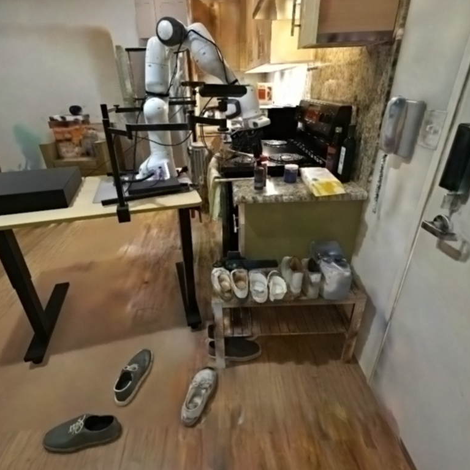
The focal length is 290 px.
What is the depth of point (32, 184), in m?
1.34
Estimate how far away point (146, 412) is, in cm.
130.4
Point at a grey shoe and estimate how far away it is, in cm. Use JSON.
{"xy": [98, 432], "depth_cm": 116.4}
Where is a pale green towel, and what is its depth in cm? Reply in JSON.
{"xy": [216, 201], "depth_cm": 172.1}
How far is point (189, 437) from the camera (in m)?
1.20
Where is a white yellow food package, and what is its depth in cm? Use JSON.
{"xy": [316, 178], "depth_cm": 133.2}
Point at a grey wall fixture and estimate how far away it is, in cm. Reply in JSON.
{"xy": [396, 116], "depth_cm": 99.2}
